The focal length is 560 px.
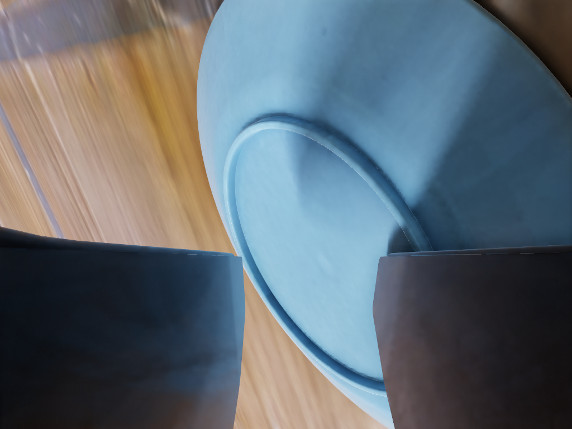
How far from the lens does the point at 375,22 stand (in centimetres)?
7.3

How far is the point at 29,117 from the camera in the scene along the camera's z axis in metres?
0.26

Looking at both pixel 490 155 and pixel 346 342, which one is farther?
pixel 346 342

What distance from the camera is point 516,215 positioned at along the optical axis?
0.07 m

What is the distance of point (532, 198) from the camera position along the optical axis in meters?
0.07

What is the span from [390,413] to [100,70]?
4.94 inches

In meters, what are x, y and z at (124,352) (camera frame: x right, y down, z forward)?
(-0.008, 0.007, 0.028)

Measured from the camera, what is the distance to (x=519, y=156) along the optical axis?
65 mm

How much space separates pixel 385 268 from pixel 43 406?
6.1 cm

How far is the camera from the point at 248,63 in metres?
0.09

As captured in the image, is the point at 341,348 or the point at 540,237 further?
the point at 341,348

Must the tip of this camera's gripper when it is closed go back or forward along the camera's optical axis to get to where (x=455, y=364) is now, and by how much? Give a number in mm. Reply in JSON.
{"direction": "back", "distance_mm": 37}

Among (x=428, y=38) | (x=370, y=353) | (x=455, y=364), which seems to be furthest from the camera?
(x=370, y=353)

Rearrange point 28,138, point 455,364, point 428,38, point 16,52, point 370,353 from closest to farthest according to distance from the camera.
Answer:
point 455,364
point 428,38
point 370,353
point 16,52
point 28,138

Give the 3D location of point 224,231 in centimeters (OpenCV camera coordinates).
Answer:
(-1.7, 0.5, 15.1)

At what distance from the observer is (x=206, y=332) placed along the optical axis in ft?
0.17

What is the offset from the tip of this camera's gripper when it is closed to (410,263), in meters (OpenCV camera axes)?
(0.010, -0.005, -0.023)

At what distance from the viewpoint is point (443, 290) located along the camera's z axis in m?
0.05

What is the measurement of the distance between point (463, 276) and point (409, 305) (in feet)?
0.06

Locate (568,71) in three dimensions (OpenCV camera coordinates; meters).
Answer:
(0.031, -0.016, 0.062)

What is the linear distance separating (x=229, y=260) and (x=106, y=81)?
0.400ft

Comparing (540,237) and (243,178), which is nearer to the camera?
(540,237)

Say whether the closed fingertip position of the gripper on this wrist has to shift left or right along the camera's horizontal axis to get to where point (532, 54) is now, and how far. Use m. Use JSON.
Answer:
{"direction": "right", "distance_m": 0.024}

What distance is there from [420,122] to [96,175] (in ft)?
0.57

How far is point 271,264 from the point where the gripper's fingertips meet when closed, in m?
0.03

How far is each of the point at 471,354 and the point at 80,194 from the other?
23.5 cm

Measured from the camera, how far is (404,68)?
0.233 ft
